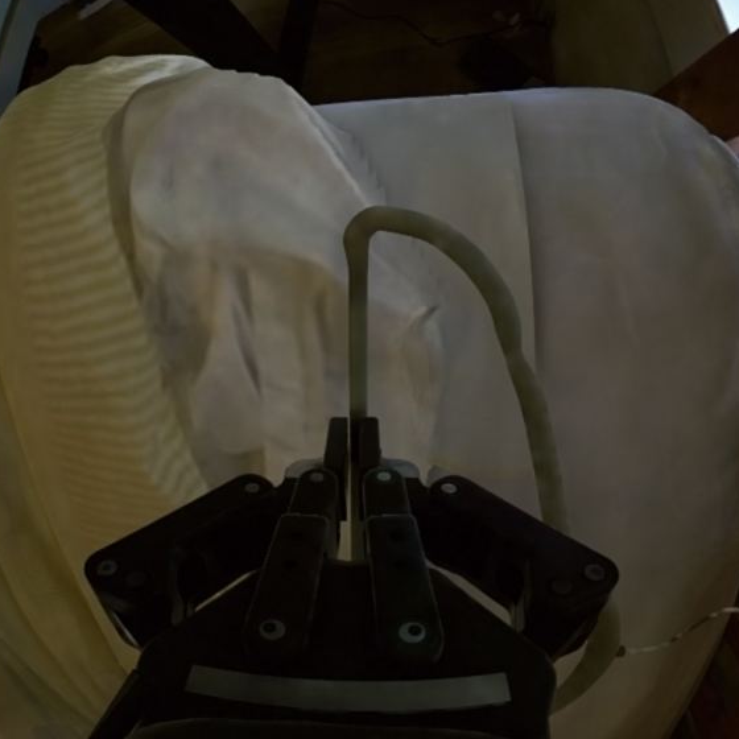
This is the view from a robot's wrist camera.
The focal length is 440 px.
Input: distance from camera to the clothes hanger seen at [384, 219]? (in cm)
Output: 15.6 cm
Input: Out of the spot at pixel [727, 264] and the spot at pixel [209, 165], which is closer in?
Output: the spot at pixel [209, 165]
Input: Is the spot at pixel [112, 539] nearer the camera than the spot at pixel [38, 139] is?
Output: no
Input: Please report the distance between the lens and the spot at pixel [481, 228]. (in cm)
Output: 20.6 cm
